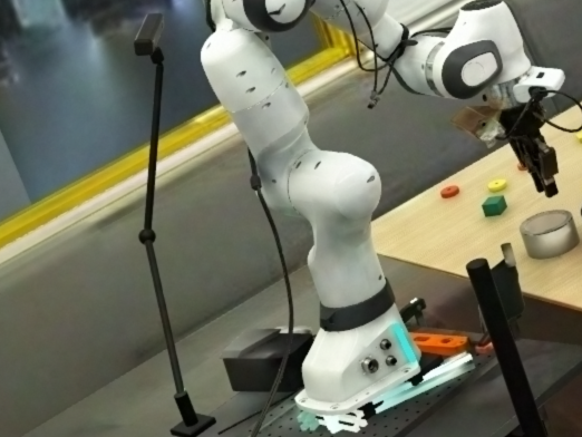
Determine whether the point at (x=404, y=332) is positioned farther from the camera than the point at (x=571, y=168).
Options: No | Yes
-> No
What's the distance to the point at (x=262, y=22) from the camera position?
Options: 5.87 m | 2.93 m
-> 2.93 m
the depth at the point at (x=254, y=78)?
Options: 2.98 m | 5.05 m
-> 2.98 m
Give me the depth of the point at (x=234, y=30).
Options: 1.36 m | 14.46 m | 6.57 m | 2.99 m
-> 2.99 m
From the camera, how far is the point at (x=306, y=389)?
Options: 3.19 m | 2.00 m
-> 3.19 m
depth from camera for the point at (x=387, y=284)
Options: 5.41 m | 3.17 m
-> 3.17 m
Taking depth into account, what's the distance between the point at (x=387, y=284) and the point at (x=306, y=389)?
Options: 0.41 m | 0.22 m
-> 0.22 m
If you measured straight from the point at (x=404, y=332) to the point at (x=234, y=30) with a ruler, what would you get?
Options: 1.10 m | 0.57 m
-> 0.57 m
